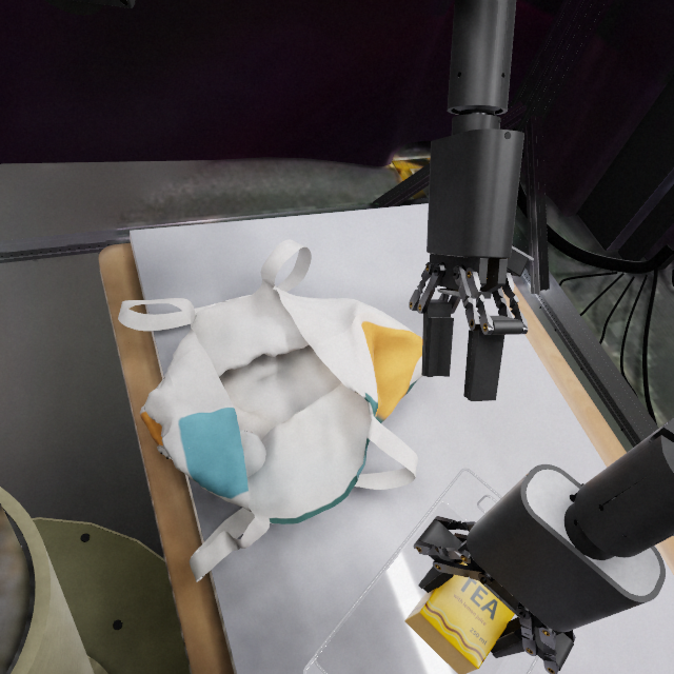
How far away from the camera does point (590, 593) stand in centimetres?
39.3

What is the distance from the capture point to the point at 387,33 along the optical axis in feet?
5.764

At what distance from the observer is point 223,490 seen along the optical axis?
0.623 metres

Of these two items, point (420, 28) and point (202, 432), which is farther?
point (420, 28)

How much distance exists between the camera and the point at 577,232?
7.161ft

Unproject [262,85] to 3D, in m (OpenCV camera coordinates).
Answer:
(-0.209, -0.708, 1.813)

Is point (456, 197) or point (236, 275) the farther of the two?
point (236, 275)

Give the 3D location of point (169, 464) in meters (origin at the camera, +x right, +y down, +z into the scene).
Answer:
(-0.188, 0.143, 0.721)

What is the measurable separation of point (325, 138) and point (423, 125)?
12.69 inches

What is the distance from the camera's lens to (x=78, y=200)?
1746 mm

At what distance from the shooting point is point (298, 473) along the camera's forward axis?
68.8 cm

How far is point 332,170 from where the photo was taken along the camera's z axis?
2.072 meters

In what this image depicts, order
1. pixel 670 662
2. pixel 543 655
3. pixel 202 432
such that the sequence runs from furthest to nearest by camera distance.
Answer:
pixel 670 662, pixel 202 432, pixel 543 655

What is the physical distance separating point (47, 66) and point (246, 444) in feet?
4.353

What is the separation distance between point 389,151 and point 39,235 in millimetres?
1090

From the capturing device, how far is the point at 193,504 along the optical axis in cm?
69.0

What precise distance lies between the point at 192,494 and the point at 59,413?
2.713ft
